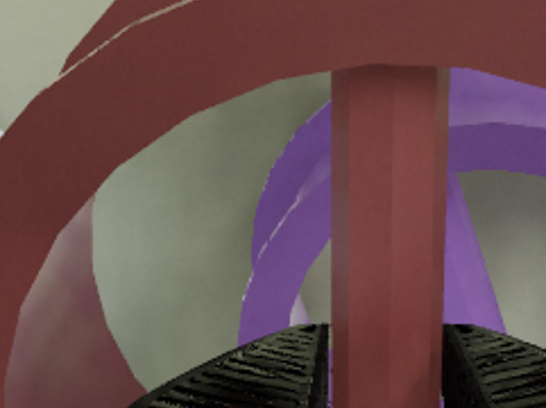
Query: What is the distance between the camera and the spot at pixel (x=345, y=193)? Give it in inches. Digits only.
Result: 7.2
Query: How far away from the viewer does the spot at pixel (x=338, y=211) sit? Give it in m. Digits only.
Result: 0.186
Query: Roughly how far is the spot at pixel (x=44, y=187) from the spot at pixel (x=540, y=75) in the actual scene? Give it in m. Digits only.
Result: 0.070
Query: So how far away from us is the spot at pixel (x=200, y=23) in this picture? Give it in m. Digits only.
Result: 0.156
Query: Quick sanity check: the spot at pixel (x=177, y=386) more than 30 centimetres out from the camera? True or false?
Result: false
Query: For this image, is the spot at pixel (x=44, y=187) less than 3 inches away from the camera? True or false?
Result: false
